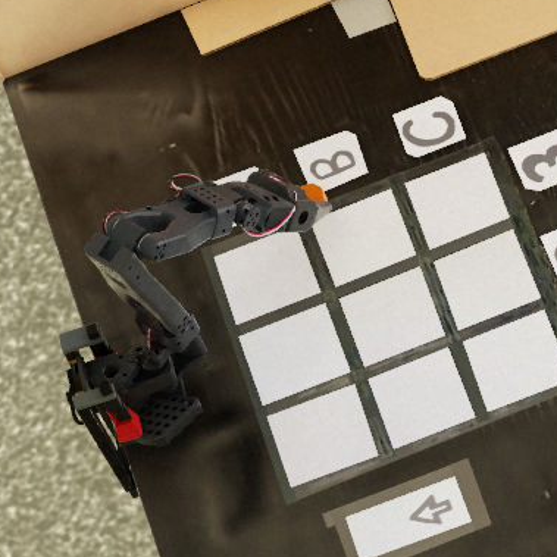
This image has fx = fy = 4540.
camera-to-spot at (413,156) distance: 4.5 metres
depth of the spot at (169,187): 4.6 metres
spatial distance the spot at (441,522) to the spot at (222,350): 0.3 metres
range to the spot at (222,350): 4.5 metres
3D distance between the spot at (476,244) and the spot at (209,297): 0.3 metres
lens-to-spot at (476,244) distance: 4.5 metres
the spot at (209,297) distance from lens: 4.5 metres
